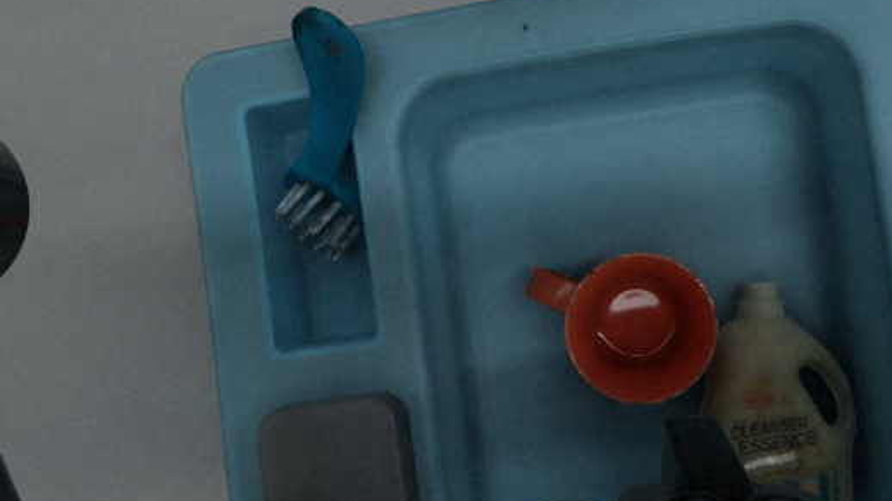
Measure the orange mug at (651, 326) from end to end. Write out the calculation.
Physical size ~ 5.8 cm
Edges: (565, 338), (716, 318)
Size in pixels = sqrt((716 - 565)**2 + (338 - 318)**2) = 152 px
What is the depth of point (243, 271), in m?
0.288
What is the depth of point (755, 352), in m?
0.308
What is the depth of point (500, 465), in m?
0.336
